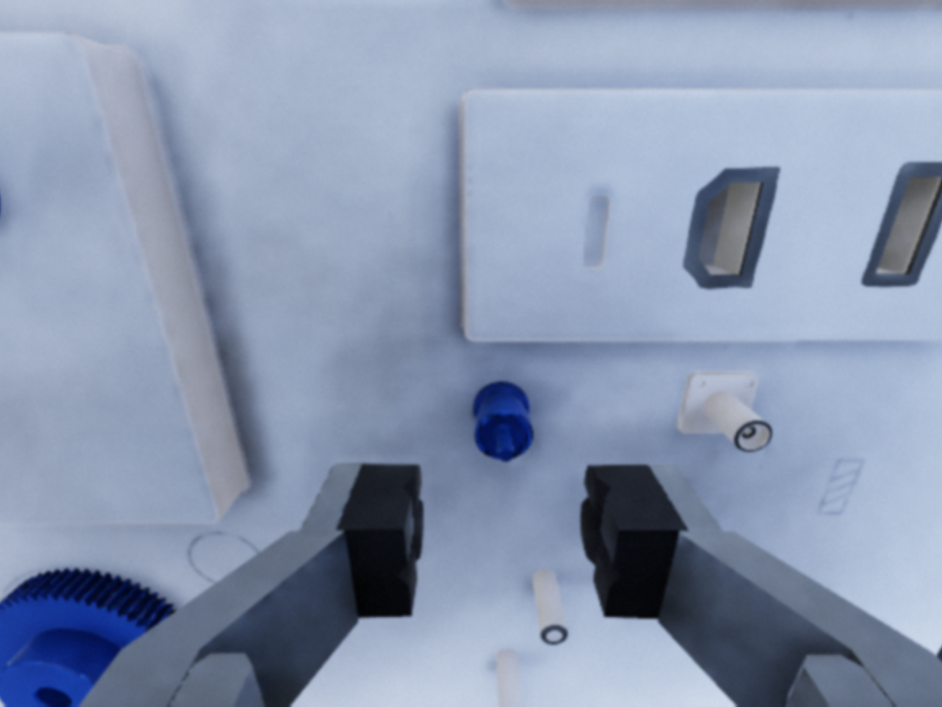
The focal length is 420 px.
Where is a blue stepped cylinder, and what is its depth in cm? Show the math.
Pixel: (504, 441)
Opposite edges: (474, 423), (529, 419)
Span in the image = sqrt((529 - 474)**2 + (423 - 419)**2) = 55 px
Real span ~ 1.3 cm
Distance = focal length * real span / span in the image = 420 * 1.3 / 55 = 9.9 cm
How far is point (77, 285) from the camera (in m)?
0.086
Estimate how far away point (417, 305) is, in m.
0.101
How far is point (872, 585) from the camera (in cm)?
13.7
